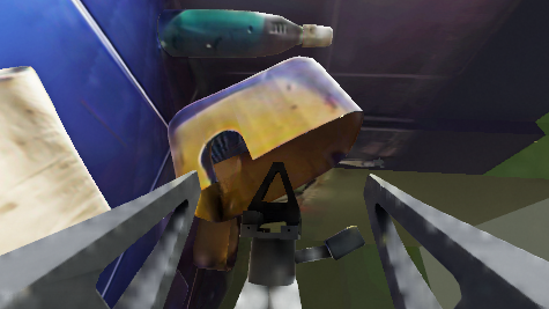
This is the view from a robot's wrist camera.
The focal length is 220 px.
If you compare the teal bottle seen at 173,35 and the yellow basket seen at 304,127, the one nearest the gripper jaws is the yellow basket.
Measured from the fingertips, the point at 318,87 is 11.5 centimeters away.
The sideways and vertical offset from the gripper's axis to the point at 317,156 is 4.8 centimeters right and 10.9 centimeters down.
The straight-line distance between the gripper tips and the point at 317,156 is 21.3 centimeters.
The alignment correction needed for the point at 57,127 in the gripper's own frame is 20.4 centimeters left and 1.0 centimeters down.
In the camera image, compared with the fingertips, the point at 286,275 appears lower.
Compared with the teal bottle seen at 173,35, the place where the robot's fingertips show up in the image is lower.
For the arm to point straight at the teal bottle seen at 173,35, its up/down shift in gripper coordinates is 5.2 centimeters up.
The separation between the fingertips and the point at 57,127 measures 21.9 centimeters.
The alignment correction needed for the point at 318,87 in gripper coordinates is 3.2 centimeters right and 1.9 centimeters up.
